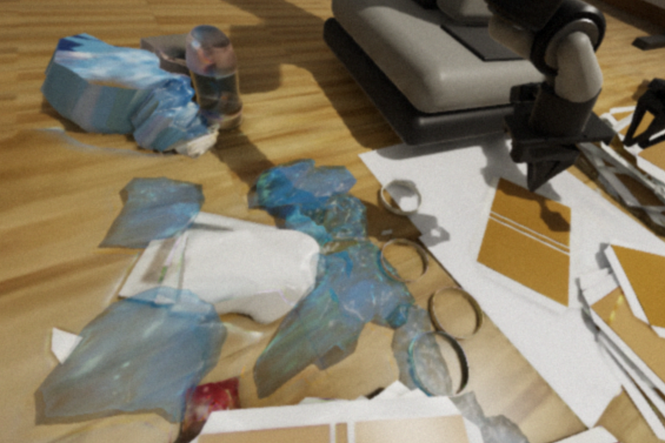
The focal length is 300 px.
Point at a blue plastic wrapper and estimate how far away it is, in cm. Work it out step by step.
Pixel: (158, 351)
Opposite edges: (130, 296), (131, 414)
Apparent span = √((131 - 130)² + (414 - 296)²) = 118 px
True span ≈ 12.6 cm
Distance from the camera = focal length × true span / apparent span = 300 × 12.6 / 118 = 32.0 cm
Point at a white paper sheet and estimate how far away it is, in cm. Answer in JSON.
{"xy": [566, 336], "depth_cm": 45.7}
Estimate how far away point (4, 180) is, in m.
0.459
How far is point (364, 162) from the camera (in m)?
0.622
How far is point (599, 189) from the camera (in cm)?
71.1
